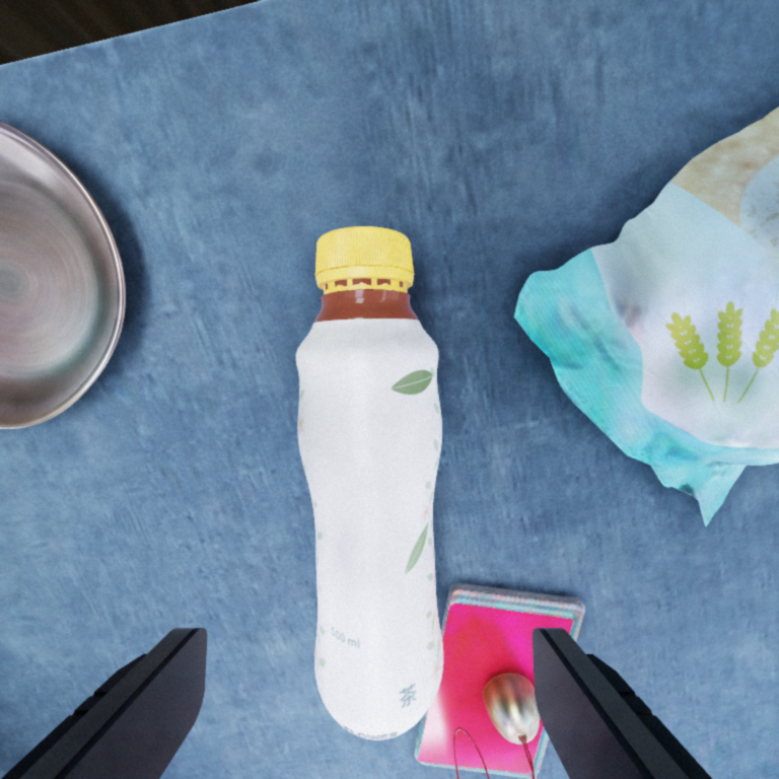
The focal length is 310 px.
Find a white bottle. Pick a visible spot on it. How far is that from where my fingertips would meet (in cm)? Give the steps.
Where the fingertips would meet: at (370, 646), depth: about 8.6 cm
White bottle: at (377, 631), depth: about 11.9 cm
Ahead = object depth - fingertip depth = 11.9 - 8.6 = 3.3 cm
Right of the fingertips: about 0.1 cm
Down from the fingertips: about 2.2 cm
Straight-line distance = sqrt(ahead^2 + right^2 + down^2) = sqrt(3.3^2 + 0.1^2 + 2.2^2) = 4.0 cm
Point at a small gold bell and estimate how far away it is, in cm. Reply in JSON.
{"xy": [509, 710], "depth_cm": 16.7}
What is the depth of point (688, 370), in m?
0.128
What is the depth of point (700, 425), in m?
0.133
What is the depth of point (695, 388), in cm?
12.9
